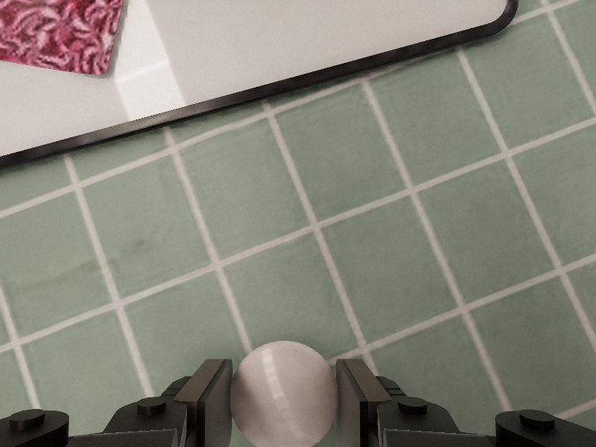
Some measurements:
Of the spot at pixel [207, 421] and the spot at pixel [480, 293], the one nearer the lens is the spot at pixel [207, 421].
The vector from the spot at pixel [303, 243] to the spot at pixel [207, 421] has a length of 8.0 centimetres.
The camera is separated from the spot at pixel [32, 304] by 14.8 centimetres.
